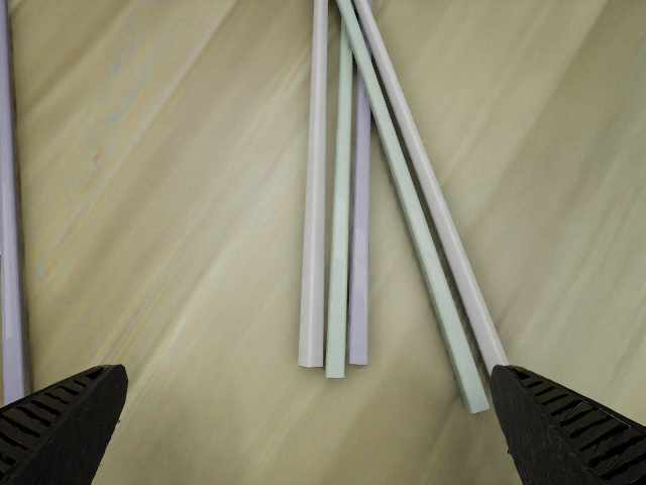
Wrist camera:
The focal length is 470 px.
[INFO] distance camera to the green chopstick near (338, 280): 184 millimeters
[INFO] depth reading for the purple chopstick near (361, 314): 182 millimeters
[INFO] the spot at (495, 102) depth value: 202 millimeters
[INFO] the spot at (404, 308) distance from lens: 190 millimeters
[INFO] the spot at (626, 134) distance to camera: 200 millimeters
